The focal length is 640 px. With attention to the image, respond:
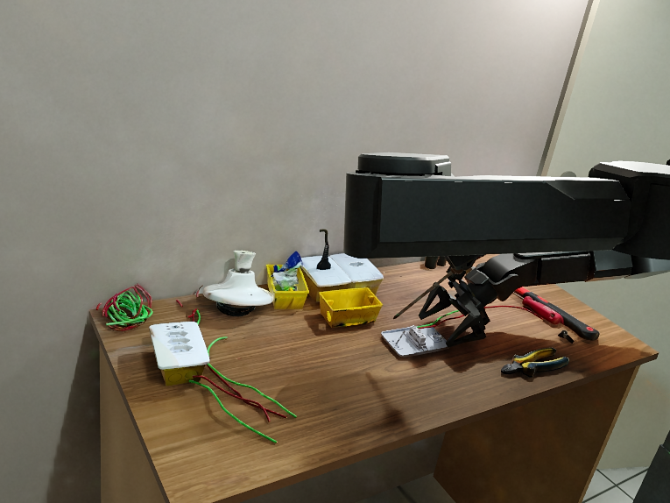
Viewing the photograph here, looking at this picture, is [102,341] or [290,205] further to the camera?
[290,205]

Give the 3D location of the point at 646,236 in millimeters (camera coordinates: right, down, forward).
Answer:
(378, -19, 758)

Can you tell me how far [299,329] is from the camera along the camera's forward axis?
126.1 cm

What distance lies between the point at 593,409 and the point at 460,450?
0.558 m

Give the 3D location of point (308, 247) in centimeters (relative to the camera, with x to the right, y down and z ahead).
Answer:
(-5.6, -0.9, 141.5)

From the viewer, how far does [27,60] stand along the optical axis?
38.96 inches

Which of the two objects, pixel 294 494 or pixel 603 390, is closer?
pixel 603 390

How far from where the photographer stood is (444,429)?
1.072 metres

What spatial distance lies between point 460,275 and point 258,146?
457 millimetres

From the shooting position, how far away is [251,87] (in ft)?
3.873

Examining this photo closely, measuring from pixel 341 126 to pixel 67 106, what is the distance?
0.510 metres

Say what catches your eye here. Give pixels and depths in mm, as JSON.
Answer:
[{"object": "white triple outlet", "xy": [174, 346], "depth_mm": 1076}, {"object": "white socket outlet", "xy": [412, 335], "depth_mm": 1269}, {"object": "empty yellow wall box", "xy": [334, 304], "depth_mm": 1330}]

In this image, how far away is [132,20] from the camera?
40.68 inches

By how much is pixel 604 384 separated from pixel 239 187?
947mm

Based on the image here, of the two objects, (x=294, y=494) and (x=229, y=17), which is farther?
(x=294, y=494)

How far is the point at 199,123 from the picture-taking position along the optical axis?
3.816 ft

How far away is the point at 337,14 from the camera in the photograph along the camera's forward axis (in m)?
1.197

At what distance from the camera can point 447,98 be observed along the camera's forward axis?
4.654 feet
